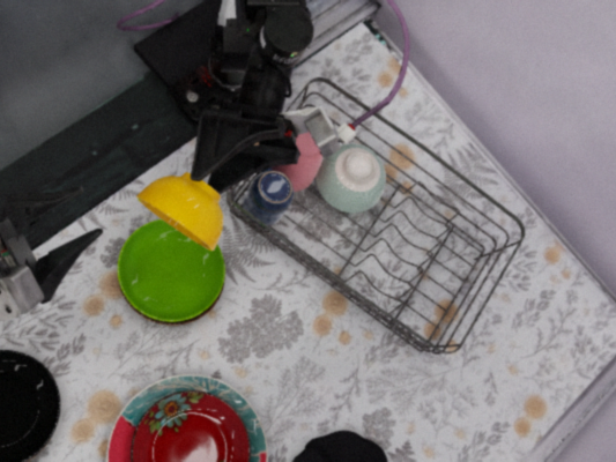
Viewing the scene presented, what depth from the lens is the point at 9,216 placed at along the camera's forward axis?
2.785ft

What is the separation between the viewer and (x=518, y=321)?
1347mm

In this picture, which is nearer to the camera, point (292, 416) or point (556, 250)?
point (292, 416)

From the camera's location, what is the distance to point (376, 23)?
4.933 feet

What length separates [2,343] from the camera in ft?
3.75

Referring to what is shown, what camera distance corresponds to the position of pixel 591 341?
1370 mm

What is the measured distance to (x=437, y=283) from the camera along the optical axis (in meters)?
1.30

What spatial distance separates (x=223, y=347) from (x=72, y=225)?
0.916 feet

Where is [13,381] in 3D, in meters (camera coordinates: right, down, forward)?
(-0.390, 0.200, 1.119)

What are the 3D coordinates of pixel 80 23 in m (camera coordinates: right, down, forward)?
(-0.356, -0.324, 1.319)

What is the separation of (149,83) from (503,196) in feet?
2.00

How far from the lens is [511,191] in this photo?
1419 millimetres

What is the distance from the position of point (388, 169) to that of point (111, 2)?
1.697ft

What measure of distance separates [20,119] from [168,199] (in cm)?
41.2

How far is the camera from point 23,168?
1224 mm

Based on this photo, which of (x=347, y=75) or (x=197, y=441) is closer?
(x=197, y=441)

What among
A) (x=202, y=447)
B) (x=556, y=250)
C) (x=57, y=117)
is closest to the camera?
(x=202, y=447)

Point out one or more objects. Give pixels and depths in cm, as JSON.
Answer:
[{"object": "yellow-orange bowl", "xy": [195, 218], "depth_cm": 96.3}, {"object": "lime green plate", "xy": [193, 283], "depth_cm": 122.1}, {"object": "dish rack", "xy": [319, 267], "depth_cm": 116.9}]
